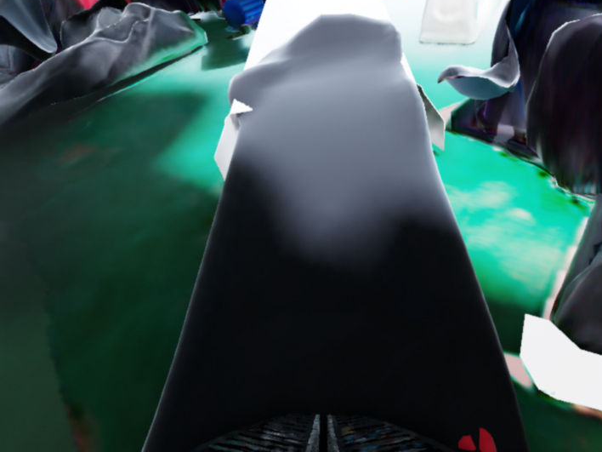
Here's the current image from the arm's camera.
The end effector points straight at point (242,168) after shifting 0.044m to the left and 0.096m up.
To be aimed dead at the white tape dispenser @ (451,17), I should move in my camera view up.
To line the gripper up with point (269,291), it should move 0.021m to the left and 0.039m up.
According to the wrist camera, point (281,225) sits relative to the claw's center line at 0.064m up.
Relative to the end effector, the white tape dispenser @ (451,17) falls on the right.
With the gripper as reference, point (281,225) sits to the left.
